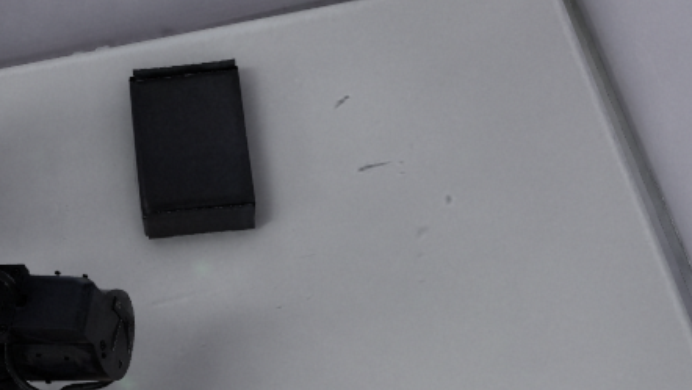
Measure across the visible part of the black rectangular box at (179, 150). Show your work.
Real size ≈ 8.4 cm
Edge pixels: (133, 155), (247, 143)
Apparent size = √((247 - 133)² + (155 - 143)²) = 115 px
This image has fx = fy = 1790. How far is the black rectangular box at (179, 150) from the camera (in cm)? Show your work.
Depth = focal length × real size / apparent size = 1790 × 8.4 / 115 = 130.7 cm
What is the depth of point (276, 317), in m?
1.270
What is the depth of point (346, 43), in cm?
138.7
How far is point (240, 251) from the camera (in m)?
1.295
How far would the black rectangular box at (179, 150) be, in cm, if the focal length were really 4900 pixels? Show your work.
Depth = focal length × real size / apparent size = 4900 × 8.4 / 115 = 357.9 cm
